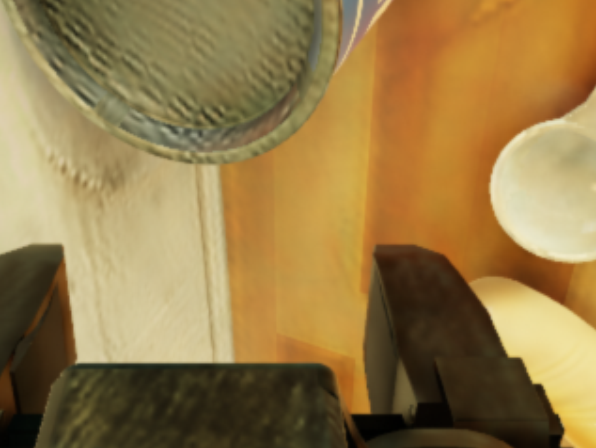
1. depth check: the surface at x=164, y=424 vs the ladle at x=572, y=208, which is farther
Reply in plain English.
I think the ladle at x=572, y=208.
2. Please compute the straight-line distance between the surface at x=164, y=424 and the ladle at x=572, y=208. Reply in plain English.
I'd say 6.4 in.
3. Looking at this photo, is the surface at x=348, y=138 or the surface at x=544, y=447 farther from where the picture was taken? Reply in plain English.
I'd go with the surface at x=348, y=138.
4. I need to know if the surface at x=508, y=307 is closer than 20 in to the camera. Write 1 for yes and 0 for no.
1
